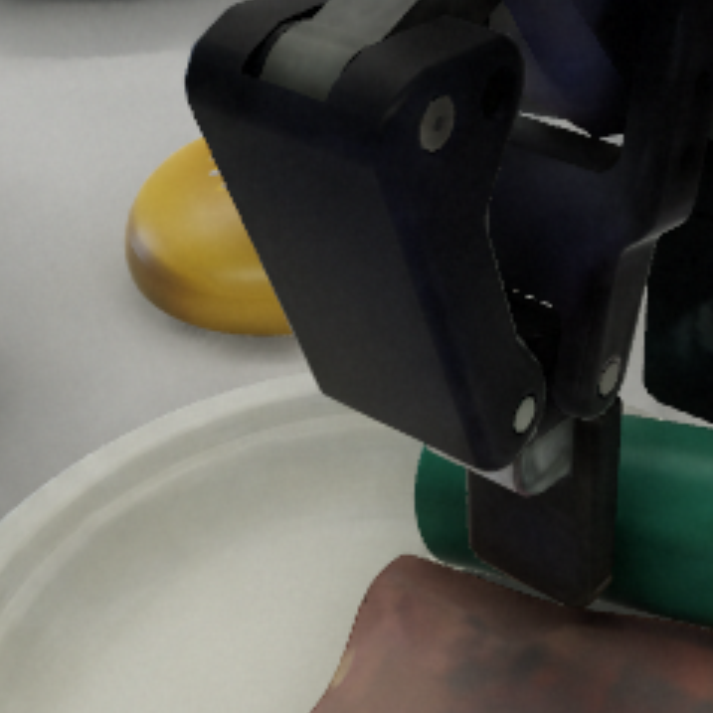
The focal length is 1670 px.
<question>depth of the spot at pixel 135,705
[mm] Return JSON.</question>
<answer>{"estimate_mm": 261}</answer>
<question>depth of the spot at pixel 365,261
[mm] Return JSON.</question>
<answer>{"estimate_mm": 172}</answer>
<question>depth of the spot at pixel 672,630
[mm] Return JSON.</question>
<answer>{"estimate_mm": 250}</answer>
